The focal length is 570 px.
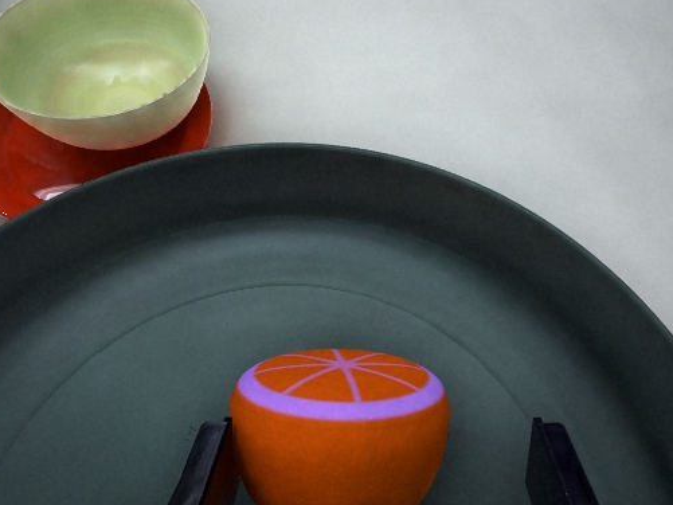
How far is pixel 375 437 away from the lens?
0.125 metres

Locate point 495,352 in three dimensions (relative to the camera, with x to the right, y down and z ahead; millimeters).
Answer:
(52, 33, 184)

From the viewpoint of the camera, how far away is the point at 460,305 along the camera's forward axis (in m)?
0.192

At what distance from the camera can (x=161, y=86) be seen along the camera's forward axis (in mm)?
246

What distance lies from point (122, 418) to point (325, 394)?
8.0cm

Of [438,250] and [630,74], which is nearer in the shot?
[438,250]

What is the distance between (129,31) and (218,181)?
0.330 ft

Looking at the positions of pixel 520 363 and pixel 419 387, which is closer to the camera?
pixel 419 387

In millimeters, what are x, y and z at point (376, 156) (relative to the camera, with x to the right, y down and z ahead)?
(13, -32, 188)

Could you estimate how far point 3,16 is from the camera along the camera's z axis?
222 mm

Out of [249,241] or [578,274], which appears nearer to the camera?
[578,274]

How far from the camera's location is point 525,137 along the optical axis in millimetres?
237

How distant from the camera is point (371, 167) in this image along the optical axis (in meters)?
0.190

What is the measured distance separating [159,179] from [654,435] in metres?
0.172

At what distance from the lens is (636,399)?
6.49 inches

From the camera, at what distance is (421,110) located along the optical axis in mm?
246

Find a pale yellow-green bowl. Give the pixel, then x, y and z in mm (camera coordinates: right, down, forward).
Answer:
(92, 49), at (-103, -87, 249)

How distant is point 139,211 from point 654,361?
16.7 cm
